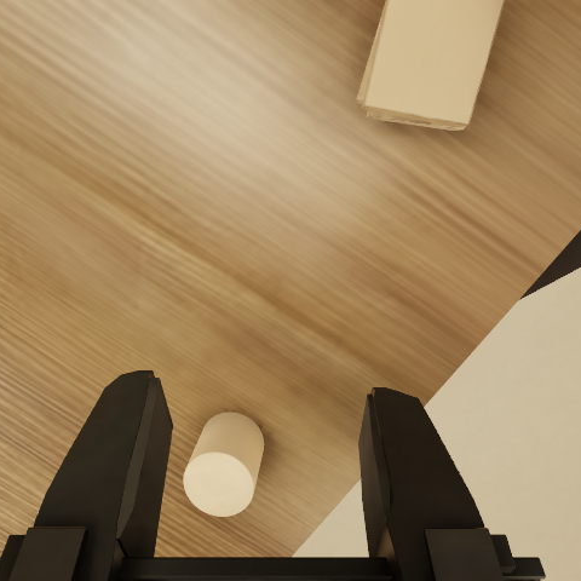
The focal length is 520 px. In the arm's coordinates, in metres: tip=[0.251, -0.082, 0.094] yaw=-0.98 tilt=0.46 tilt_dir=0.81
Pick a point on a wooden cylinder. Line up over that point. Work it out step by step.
Wooden cylinder: at (240, 454)
Going straight down, the gripper lands at: (292, 293)
Offset right in the image ≈ -0.018 m
Offset up in the image ≈ -0.058 m
Image right, in the arm's axes = (cos(yaw), sin(yaw)) = (cos(-0.98), sin(-0.98)) = (0.557, -0.830)
Image up, in the arm's axes = (-sin(yaw), cos(yaw)) = (0.830, 0.557)
Move = offset right × image right + offset up × image up = -0.018 × (0.557, -0.830) + (-0.058) × (0.830, 0.557) = (-0.058, -0.017) m
Goal = tip + move = (0.251, -0.082) + (-0.058, -0.017) = (0.193, -0.099) m
Length of the move = √((-0.058)² + (-0.017)²) = 0.060 m
Already lined up (within 0.02 m)? 0.060 ≥ 0.02, so no
